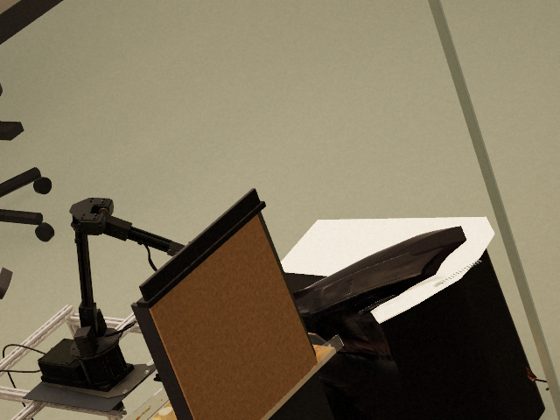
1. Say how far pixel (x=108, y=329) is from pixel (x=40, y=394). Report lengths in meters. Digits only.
0.20
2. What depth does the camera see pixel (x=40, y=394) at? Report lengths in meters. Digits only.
4.38
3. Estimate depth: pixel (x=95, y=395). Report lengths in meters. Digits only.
4.30
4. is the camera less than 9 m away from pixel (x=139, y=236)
yes
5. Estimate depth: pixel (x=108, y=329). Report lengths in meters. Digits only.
4.34
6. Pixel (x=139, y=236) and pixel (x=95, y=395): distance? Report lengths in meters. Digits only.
0.37
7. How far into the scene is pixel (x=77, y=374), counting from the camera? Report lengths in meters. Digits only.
4.32
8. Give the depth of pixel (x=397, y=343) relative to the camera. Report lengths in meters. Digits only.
4.39
